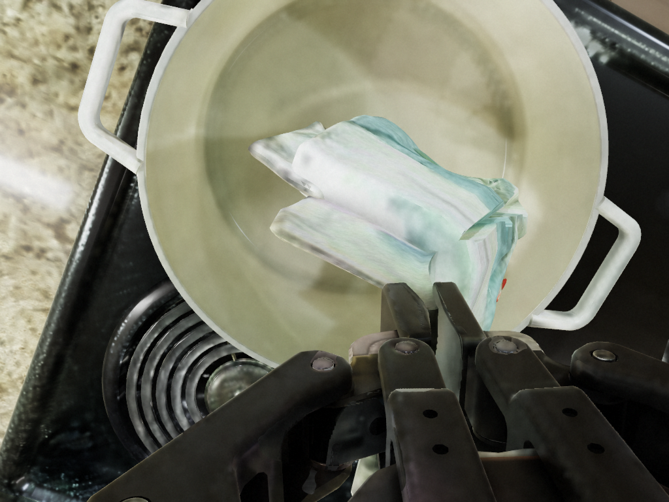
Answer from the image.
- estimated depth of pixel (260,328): 359 mm.
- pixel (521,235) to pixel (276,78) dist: 193 mm.
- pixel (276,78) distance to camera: 387 mm.
